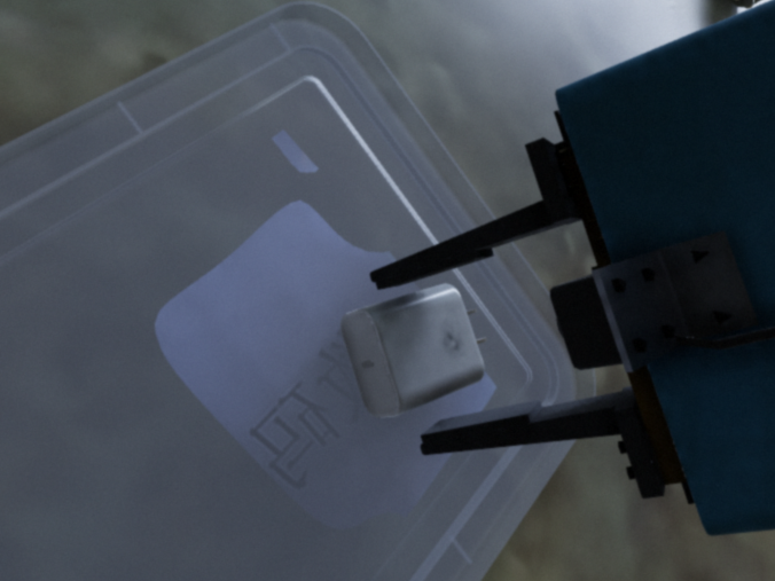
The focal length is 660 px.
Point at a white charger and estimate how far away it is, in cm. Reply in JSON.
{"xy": [431, 366], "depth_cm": 24.7}
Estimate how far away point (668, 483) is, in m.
0.198
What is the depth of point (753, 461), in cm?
18.2
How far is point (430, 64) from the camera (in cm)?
32.9
